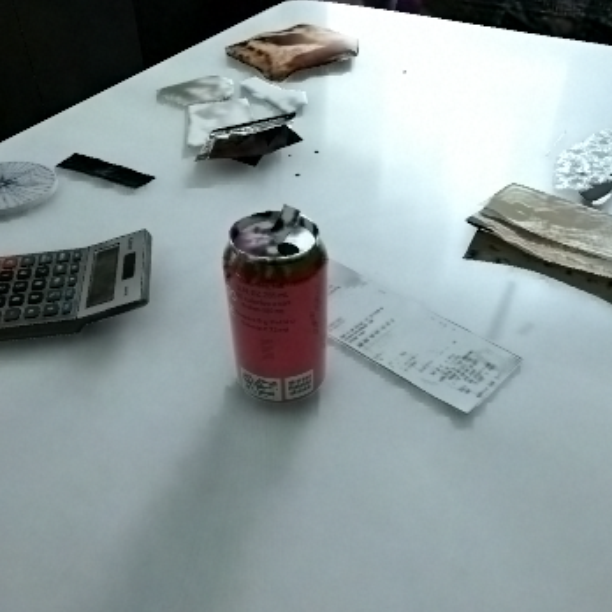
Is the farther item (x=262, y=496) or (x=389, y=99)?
(x=389, y=99)

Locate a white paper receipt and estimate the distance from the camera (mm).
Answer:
(454, 361), 482 mm

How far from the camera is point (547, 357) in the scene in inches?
19.13

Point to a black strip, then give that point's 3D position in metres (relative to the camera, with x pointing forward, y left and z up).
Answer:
(83, 162), at (0.737, 0.240, 0.153)

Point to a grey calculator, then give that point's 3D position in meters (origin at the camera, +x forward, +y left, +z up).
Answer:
(97, 269), at (0.551, 0.171, 0.028)

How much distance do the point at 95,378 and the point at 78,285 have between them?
0.097 metres

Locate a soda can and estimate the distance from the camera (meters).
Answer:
(296,285), 0.385 meters

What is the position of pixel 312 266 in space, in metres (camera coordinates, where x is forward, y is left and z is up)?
(0.389, -0.004, 0.023)

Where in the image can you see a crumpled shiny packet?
(238, 138)

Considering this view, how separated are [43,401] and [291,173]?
37.7 cm

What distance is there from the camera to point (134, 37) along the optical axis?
61.84 inches

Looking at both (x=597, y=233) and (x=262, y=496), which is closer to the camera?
(x=262, y=496)

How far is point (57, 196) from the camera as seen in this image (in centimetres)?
68.5

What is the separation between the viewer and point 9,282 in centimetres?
54.6

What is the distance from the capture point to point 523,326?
0.516 metres

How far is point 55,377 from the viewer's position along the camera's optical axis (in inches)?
18.84

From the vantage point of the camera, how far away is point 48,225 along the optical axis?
64.0 centimetres

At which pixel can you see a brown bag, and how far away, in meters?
(301, 48), 0.976 meters

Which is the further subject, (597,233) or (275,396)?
(597,233)

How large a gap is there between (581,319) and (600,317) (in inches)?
0.68

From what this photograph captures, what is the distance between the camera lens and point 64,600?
0.344 meters

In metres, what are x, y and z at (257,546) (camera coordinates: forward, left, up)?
(0.366, 0.028, -0.139)

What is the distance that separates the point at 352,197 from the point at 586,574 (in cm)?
43.9
